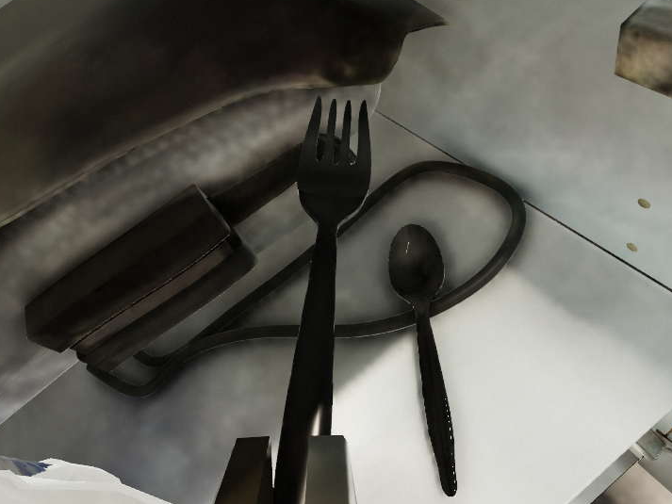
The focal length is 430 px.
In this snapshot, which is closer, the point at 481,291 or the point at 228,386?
the point at 481,291

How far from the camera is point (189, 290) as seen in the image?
204mm

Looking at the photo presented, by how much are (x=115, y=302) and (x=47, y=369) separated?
0.231ft

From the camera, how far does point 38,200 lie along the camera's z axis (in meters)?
0.163

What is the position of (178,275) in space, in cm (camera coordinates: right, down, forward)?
(-7.2, 1.1, 19.5)

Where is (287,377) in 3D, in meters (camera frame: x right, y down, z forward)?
(-0.027, 0.070, 0.239)

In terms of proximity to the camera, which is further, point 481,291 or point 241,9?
point 481,291

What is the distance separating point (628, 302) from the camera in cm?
19.2

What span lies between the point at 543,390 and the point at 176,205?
18.4cm

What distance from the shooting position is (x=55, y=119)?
18.0 centimetres

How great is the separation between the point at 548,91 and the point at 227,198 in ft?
0.480

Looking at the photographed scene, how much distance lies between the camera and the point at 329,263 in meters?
0.106

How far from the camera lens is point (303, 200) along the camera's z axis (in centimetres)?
12.5

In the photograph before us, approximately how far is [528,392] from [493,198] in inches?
4.39

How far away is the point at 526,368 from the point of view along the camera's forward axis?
19.4cm

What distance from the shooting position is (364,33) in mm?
189

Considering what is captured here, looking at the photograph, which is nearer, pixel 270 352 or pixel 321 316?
pixel 321 316
